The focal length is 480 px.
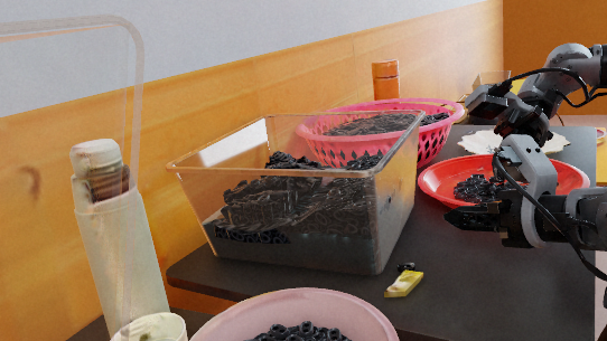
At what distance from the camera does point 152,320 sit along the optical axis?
1.598 feet

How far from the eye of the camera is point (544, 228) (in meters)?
0.476

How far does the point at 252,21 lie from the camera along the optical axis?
0.827m

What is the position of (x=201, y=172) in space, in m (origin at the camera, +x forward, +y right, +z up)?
(0.586, -0.129, -0.001)

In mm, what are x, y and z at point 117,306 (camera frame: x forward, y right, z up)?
(475, -186, -132)

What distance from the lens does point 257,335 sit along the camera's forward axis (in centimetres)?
48.2

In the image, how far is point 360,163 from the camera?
0.759 m

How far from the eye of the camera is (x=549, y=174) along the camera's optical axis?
0.510m

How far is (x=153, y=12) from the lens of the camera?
0.629 metres

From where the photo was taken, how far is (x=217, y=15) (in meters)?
0.744

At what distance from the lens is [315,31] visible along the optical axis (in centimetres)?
103.2
